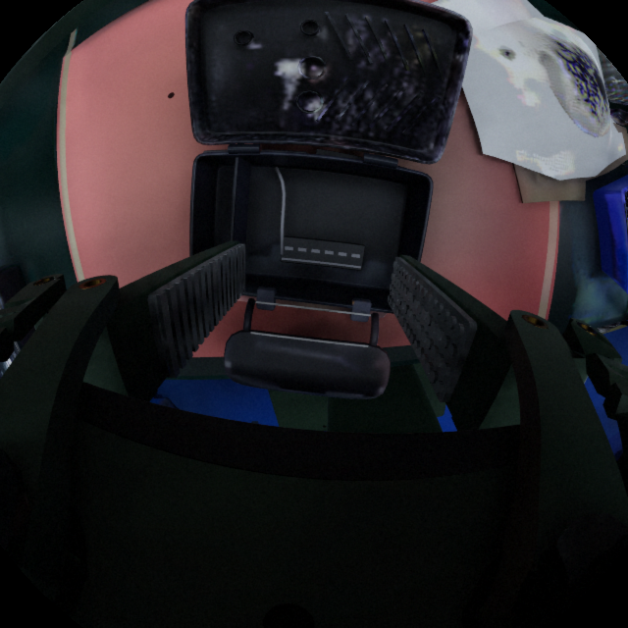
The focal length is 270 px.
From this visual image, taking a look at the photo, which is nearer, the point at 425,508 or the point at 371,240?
the point at 425,508

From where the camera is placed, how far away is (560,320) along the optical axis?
0.176m

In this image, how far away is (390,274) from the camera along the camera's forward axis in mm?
164

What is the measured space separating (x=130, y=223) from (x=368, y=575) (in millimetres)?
227

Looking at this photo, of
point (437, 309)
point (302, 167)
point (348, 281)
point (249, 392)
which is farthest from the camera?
point (249, 392)

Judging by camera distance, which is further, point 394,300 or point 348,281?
point 348,281

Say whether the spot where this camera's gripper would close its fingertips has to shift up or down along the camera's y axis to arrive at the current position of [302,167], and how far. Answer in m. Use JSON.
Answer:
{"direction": "up", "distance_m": 0.066}

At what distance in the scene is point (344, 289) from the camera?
0.160 metres

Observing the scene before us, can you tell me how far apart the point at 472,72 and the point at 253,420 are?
139.0 cm

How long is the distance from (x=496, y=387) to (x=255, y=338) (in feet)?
0.382

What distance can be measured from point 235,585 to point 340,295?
0.475 ft

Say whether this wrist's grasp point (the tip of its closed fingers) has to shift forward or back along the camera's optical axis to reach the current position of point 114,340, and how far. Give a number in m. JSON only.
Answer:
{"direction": "back", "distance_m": 0.080}

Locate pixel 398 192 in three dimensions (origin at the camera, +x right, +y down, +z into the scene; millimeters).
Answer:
(51, -72, 144)

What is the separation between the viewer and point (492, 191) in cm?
14.2

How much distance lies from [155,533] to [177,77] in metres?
0.228

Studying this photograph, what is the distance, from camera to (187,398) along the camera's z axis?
3.997 feet

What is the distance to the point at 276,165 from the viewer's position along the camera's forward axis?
0.140 m

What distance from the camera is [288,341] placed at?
0.137 meters

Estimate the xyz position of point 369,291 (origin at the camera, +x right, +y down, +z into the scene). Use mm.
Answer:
(34, -14, 162)

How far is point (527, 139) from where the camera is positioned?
0.113 meters

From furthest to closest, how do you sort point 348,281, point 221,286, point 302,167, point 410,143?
point 348,281
point 302,167
point 410,143
point 221,286

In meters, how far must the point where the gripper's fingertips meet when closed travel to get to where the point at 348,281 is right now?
0.053

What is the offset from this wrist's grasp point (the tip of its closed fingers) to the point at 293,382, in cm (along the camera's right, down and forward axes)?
(-1.3, 5.7, 2.4)

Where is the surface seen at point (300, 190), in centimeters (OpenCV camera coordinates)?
(-0.8, -7.3, 14.7)

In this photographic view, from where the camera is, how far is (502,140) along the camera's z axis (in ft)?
0.393

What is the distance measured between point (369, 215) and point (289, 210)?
0.156 feet

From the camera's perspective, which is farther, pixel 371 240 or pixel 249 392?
pixel 249 392
